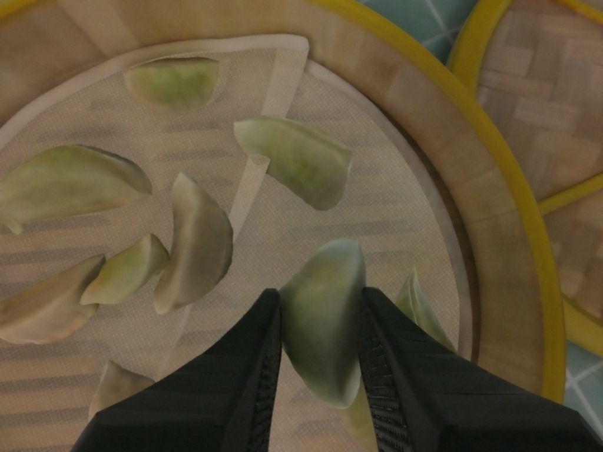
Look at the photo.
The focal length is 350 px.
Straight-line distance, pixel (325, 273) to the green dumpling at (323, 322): 0.6 inches.
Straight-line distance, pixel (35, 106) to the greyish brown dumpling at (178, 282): 4.4 inches.
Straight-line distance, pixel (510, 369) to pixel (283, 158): 4.8 inches.
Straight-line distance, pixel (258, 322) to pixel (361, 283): 1.4 inches.
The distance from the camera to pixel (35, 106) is 6.2 inches.
